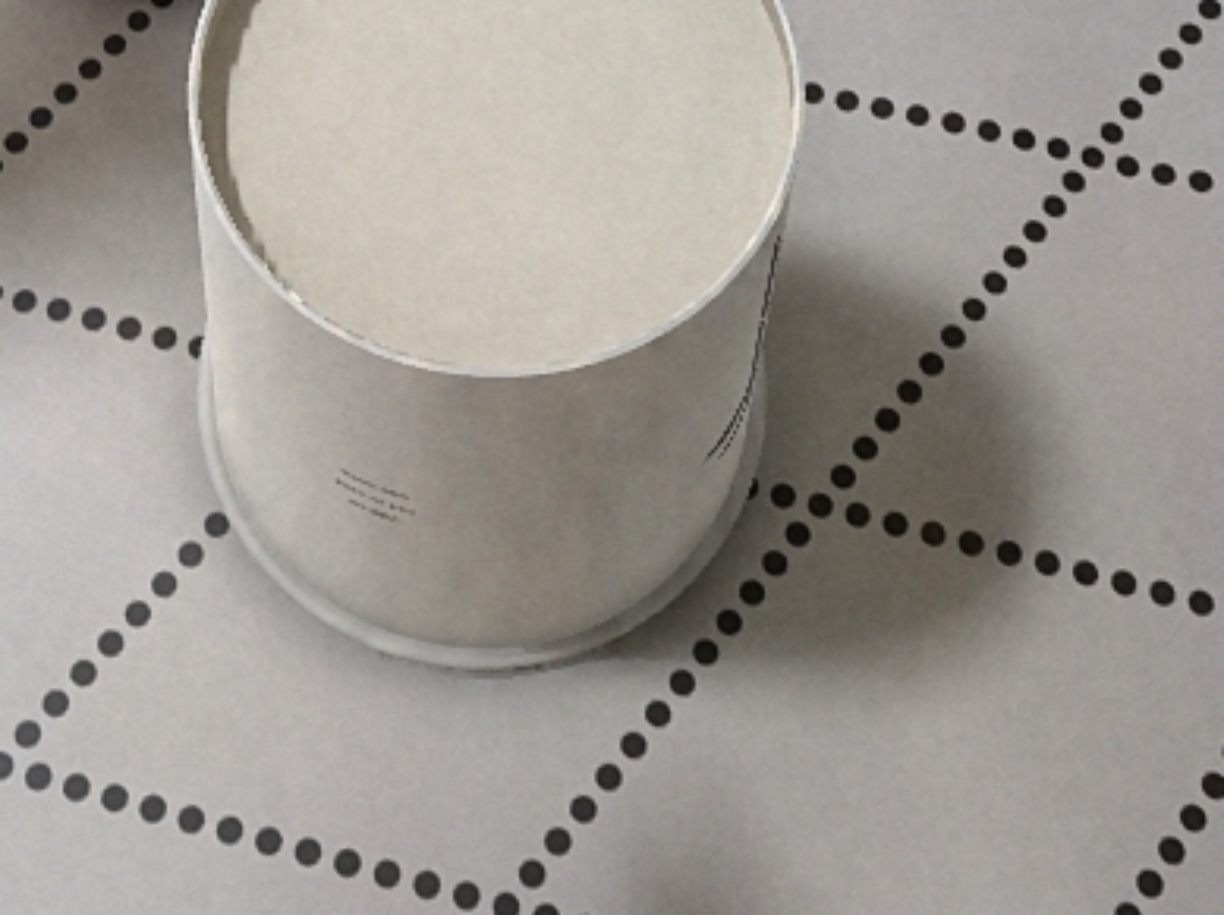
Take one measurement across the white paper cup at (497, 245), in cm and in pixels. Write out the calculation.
Actual size ≈ 4.9 cm
Edges: (202, 245), (780, 245)
Size in the image = 780 - 202 = 578 px
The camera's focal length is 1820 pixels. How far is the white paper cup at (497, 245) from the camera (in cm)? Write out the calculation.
Distance = focal length * actual size / size in the image = 1820 * 4.9 / 578 = 15.4 cm
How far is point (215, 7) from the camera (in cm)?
15.7
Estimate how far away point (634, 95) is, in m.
0.159
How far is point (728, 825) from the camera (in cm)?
22.0
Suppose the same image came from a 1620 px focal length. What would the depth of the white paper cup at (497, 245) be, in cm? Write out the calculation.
Distance = focal length * actual size / size in the image = 1620 * 4.9 / 578 = 13.7 cm
